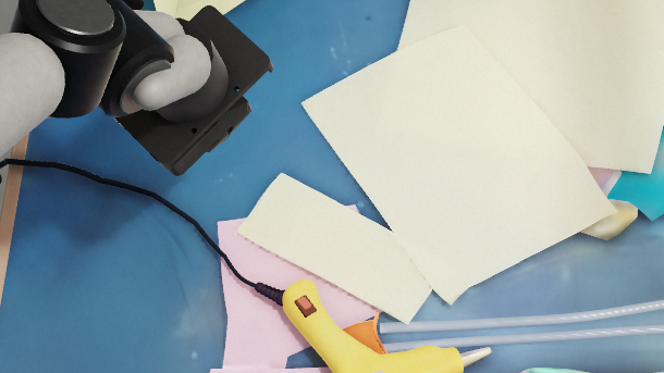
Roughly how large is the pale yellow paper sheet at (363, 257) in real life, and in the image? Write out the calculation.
True size ≈ 14.9 cm
Edge pixels: (258, 202), (429, 293)
Apparent size = √((429 - 258)² + (293 - 202)²) = 194 px
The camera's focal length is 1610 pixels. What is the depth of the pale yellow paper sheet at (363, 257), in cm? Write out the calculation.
Depth = focal length · true size / apparent size = 1610 · 14.9 / 194 = 123.7 cm
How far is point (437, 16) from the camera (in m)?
1.315
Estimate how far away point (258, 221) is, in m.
1.226
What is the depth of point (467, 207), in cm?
122.0
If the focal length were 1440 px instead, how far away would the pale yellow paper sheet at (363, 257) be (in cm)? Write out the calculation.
Depth = focal length · true size / apparent size = 1440 · 14.9 / 194 = 110.6 cm
